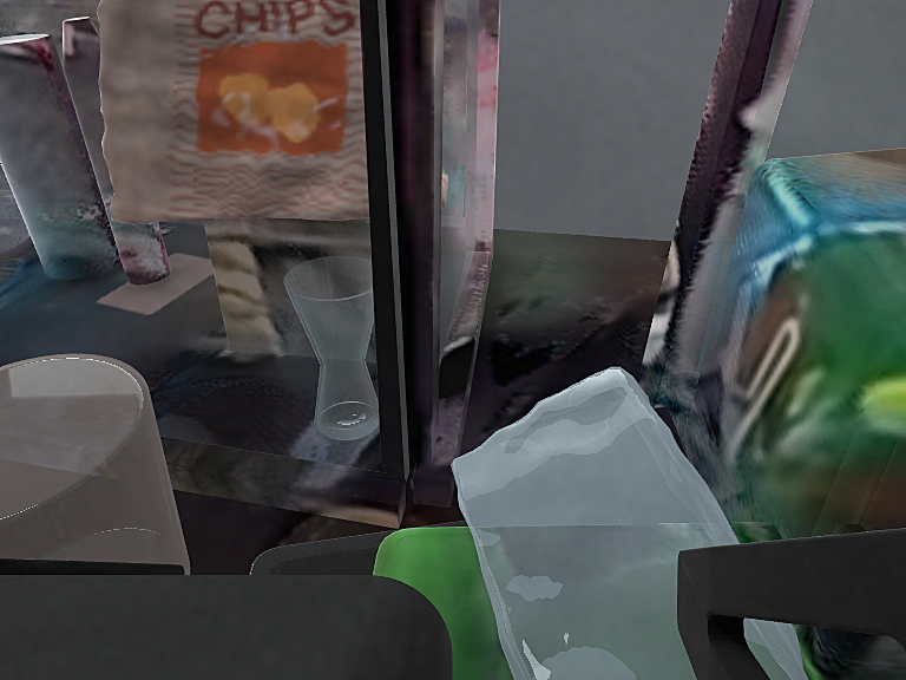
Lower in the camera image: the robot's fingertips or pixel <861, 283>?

The robot's fingertips.

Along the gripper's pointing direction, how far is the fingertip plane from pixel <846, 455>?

0.078m.

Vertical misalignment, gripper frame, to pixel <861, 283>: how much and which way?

0.059m up.

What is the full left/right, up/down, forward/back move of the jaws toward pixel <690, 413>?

0.118m to the right, 0.002m up, 0.207m forward.

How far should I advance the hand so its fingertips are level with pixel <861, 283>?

0.071m.

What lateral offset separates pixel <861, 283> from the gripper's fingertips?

0.118m to the right.

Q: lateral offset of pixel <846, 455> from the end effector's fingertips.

0.119m to the right.

